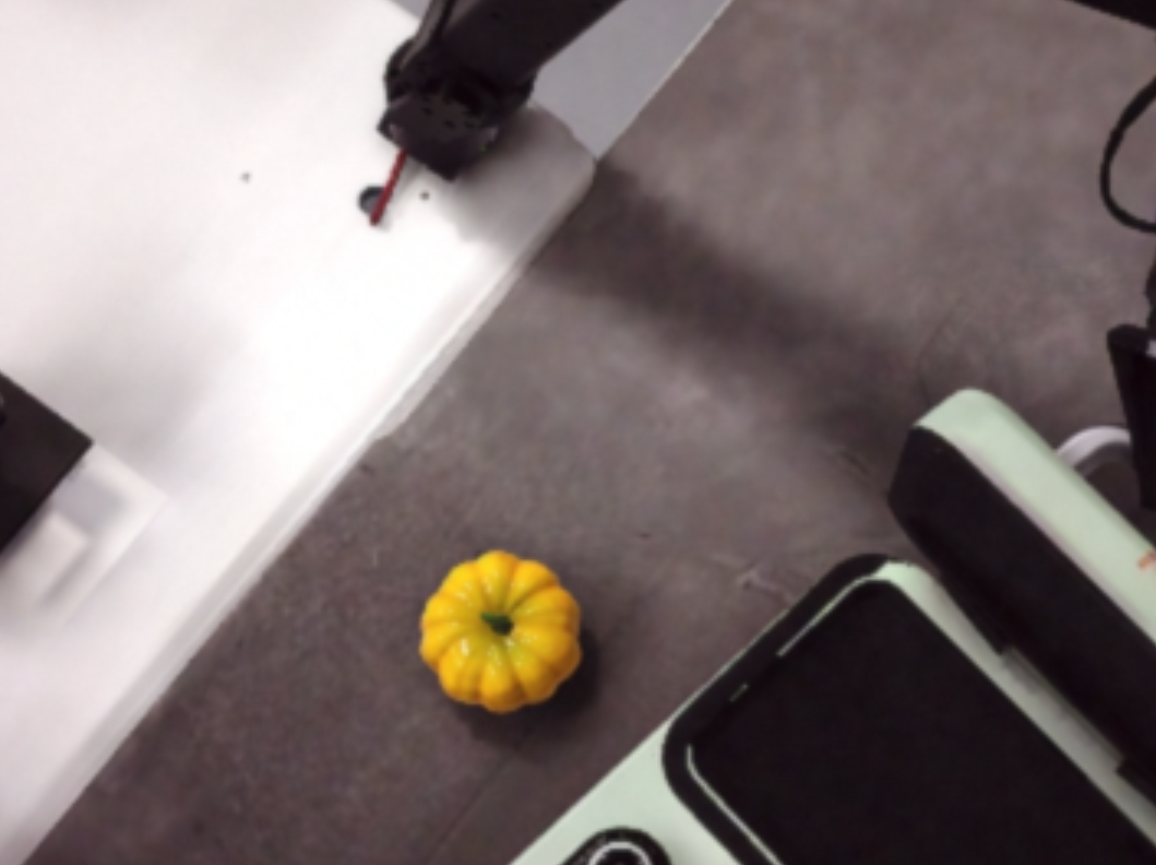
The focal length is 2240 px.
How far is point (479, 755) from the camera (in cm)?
117.0
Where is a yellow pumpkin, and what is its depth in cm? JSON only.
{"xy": [496, 607], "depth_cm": 114.1}
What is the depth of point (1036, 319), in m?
1.256
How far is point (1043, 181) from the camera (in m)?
1.284
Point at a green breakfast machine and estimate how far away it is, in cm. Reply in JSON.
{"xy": [817, 817], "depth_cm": 111.4}
